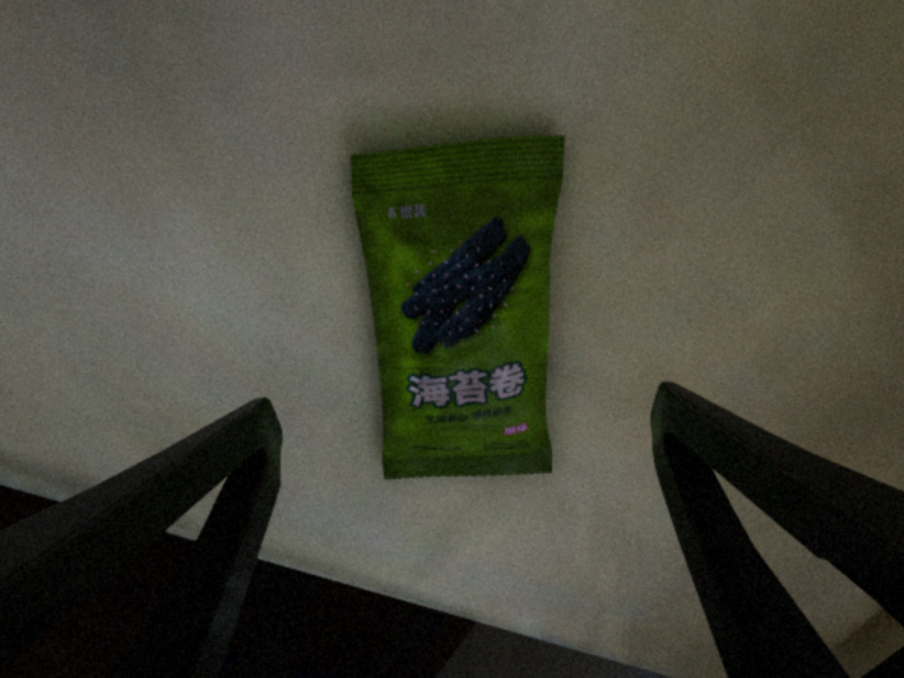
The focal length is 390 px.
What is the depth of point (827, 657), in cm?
6.8
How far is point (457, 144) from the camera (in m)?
0.137
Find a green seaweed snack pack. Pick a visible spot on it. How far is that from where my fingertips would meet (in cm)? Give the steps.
Where the fingertips would meet: pixel (465, 412), depth ~ 9.8 cm
Green seaweed snack pack: pixel (440, 229), depth ~ 13.9 cm
Ahead = object depth - fingertip depth = 13.9 - 9.8 = 4.1 cm
Right of the fingertips ~ -1.1 cm
Down from the fingertips ~ -5.5 cm
Total distance = sqrt(ahead**2 + right**2 + down**2) = sqrt(4.1**2 + (-1.1)**2 + (-5.5)**2) = 6.9 cm
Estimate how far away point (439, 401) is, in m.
0.159
